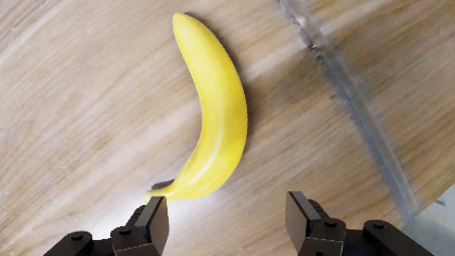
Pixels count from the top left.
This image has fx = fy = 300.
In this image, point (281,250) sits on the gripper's right.
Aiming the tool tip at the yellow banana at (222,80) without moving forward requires 1 mm to the left and 68 mm up.
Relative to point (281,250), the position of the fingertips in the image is higher.
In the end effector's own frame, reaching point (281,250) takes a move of 55 mm to the right, 91 mm down and 106 mm forward.
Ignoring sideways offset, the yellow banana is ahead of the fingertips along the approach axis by 93 mm.
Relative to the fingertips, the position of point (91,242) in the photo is lower.
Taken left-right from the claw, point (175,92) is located 43 mm to the left.
